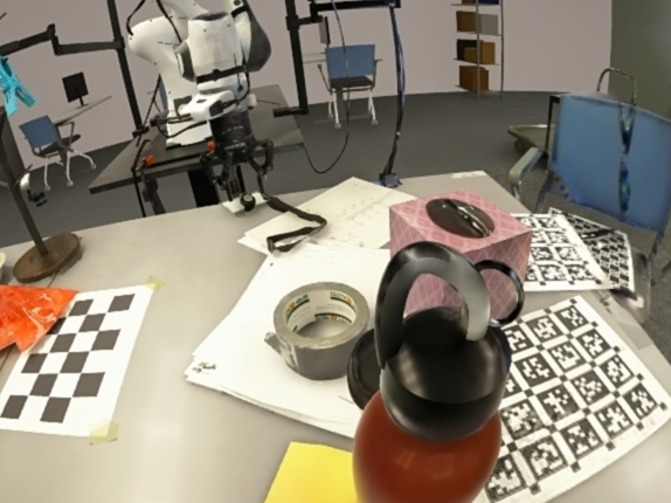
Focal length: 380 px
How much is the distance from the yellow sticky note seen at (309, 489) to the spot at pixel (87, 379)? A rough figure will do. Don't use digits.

thirty-two centimetres

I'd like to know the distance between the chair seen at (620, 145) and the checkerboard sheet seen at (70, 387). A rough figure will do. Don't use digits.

one hundred forty-eight centimetres

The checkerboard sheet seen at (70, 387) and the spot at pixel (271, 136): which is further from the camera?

the spot at pixel (271, 136)

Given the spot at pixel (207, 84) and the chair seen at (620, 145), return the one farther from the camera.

the chair seen at (620, 145)

